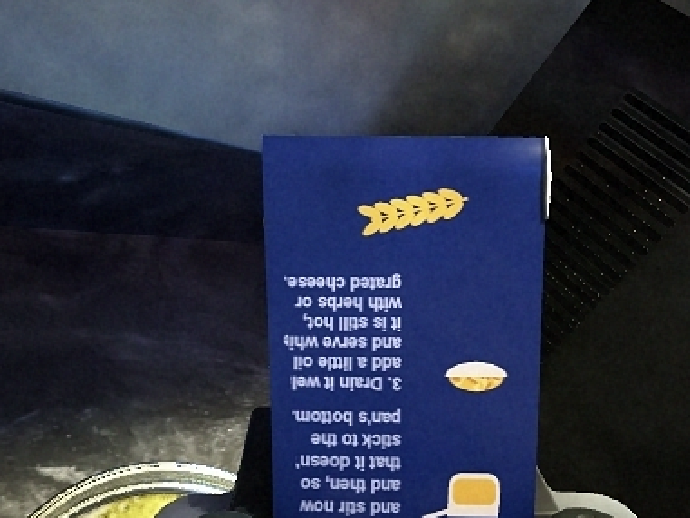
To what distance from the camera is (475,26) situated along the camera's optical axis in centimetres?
74.4

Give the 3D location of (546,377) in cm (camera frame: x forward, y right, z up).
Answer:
(58.7, 17.6, -10.4)

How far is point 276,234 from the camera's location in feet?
0.324

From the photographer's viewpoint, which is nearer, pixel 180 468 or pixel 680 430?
pixel 180 468

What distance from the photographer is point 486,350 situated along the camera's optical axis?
0.324ft

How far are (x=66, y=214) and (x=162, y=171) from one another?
8.7cm

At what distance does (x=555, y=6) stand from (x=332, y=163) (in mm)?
828

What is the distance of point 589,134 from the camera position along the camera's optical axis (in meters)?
0.570

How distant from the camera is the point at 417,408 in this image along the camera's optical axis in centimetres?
9.9

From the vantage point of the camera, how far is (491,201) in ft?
0.325

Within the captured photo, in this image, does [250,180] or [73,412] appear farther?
[250,180]

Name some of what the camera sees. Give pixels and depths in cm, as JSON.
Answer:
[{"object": "open carton box", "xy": [422, 464], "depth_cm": 9.8}]

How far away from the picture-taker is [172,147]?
0.552 meters

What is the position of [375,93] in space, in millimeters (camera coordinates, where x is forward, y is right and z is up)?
(712, 33, 180)

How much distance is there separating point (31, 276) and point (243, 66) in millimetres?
246

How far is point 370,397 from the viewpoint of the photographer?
0.098 metres

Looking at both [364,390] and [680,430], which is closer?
[364,390]

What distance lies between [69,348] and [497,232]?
40.2 cm
